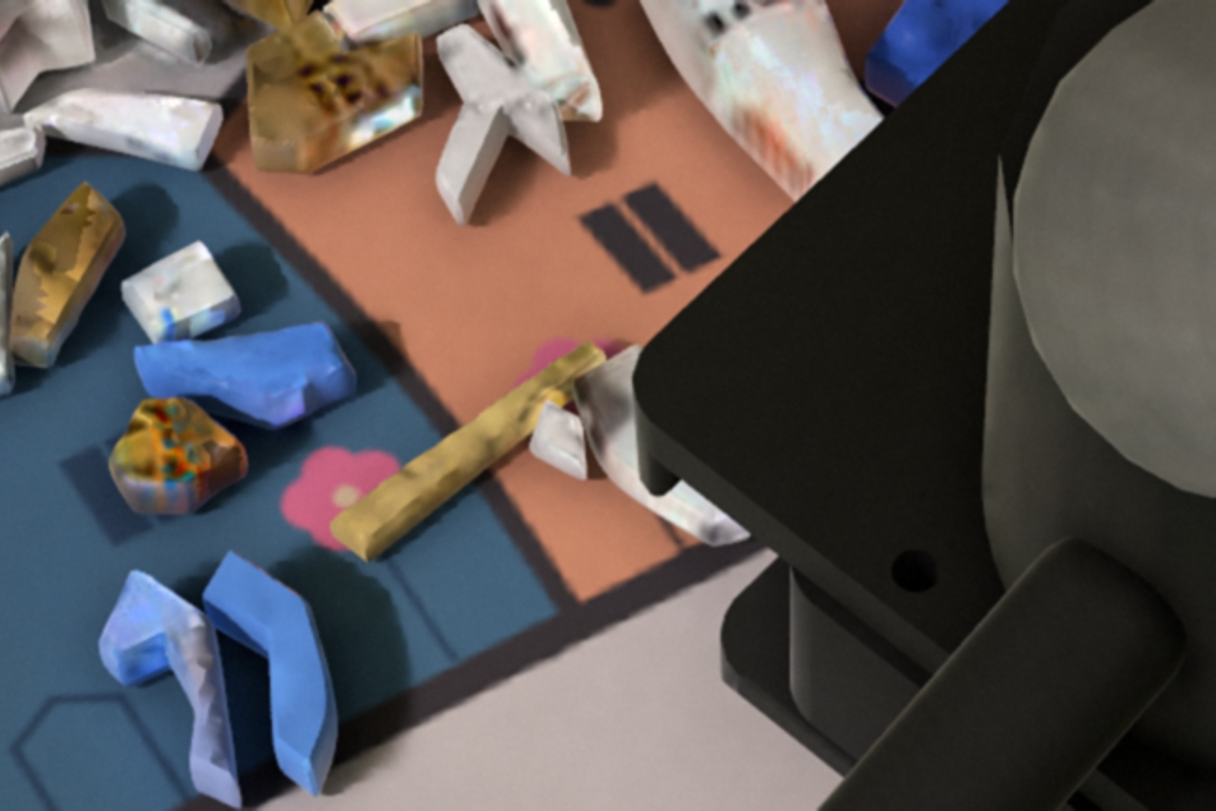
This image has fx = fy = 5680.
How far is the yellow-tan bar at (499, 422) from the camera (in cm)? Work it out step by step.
Real span ≈ 3.5 cm
Endpoints: (345, 545), (596, 346)
Span in the image = √((596 − 345)² + (545 − 346)²) = 320 px
Depth = focal length × real span ÷ span in the image = 5680 × 3.5 ÷ 320 = 62.1 cm
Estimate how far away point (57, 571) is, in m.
0.594
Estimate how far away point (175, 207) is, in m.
0.617
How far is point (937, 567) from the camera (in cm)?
46.4
